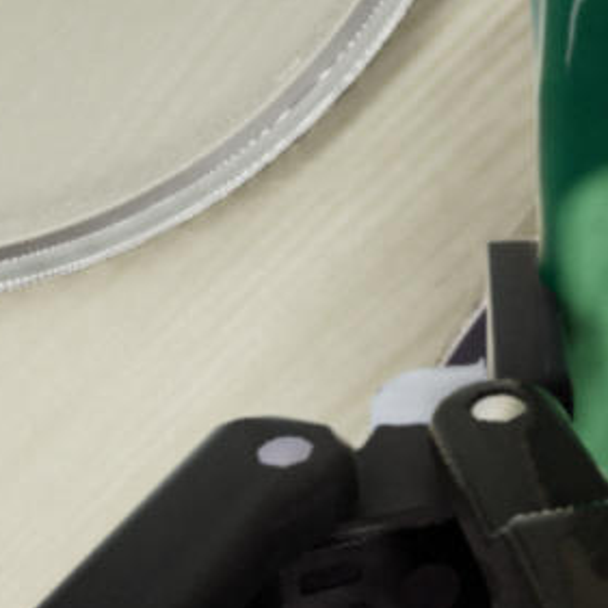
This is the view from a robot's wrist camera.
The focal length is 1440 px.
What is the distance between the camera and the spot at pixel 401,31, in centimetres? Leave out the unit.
28.8
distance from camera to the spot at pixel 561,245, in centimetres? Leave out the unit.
14.6
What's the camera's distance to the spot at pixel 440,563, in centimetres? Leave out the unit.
12.2
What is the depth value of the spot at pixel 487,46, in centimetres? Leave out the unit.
28.8
